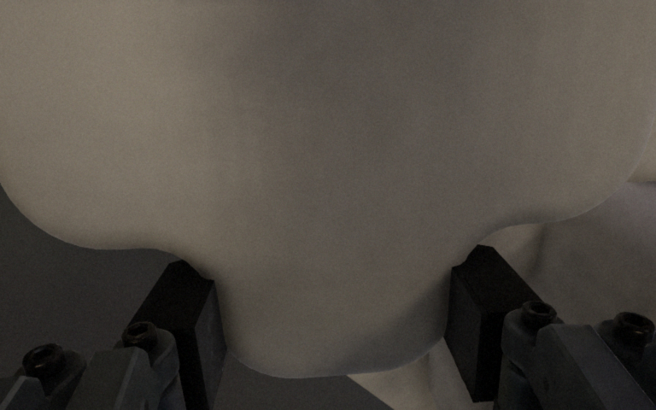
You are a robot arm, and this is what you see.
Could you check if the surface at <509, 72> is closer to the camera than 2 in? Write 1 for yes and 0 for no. 0
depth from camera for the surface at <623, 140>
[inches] About 3.3 in
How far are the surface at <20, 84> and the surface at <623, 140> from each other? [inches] About 4.4 in
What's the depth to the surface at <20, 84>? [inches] About 2.9 in
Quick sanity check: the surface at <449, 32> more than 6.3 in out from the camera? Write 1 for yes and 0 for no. 0
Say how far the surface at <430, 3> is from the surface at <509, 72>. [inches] About 0.8 in
